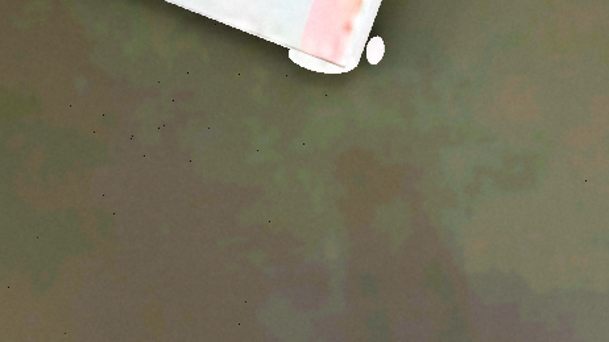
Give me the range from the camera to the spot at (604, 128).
The spot at (604, 128) sits about 13.0 inches away.

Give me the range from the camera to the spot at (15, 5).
The spot at (15, 5) sits about 13.8 inches away.

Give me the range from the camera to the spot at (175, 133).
The spot at (175, 133) sits about 13.7 inches away.

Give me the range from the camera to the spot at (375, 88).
The spot at (375, 88) sits about 13.3 inches away.

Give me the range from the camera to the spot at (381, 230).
The spot at (381, 230) sits about 13.4 inches away.

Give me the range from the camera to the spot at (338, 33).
The spot at (338, 33) sits about 12.6 inches away.

